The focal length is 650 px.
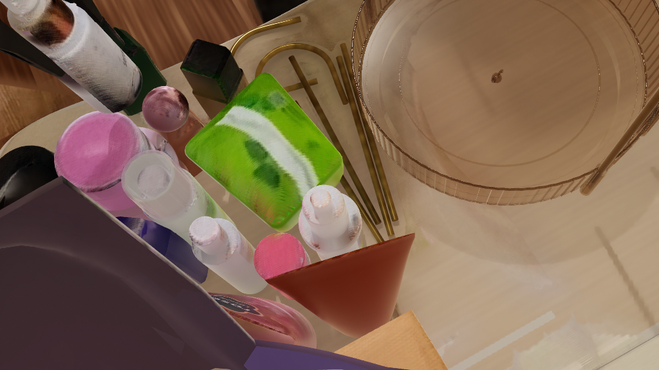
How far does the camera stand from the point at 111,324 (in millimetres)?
236

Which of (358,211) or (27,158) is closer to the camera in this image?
(358,211)

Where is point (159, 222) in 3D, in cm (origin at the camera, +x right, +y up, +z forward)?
(-11.2, -2.5, 43.1)

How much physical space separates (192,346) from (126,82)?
0.236m

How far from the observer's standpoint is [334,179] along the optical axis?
1.607ft

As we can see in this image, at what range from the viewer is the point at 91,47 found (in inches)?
14.61

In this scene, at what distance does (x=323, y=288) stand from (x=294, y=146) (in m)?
0.128

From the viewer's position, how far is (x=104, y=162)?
0.454 metres

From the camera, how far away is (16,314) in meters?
0.231

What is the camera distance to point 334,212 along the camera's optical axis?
0.404 meters

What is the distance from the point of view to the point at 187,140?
520 mm

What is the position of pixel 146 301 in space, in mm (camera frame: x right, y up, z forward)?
(-62, -40, 221)

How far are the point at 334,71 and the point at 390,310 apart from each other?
232 millimetres

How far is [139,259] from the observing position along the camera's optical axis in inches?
6.89

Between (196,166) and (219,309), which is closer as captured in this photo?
(219,309)

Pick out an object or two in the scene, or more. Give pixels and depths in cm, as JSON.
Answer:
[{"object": "green pack", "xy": [275, 167], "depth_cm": 45.8}, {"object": "reddish-brown cream tube", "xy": [354, 310], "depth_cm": 40.7}, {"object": "white bottle", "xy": [98, 53], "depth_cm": 37.9}]

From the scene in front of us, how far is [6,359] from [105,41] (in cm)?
20.8

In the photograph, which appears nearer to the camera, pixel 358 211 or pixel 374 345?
pixel 374 345
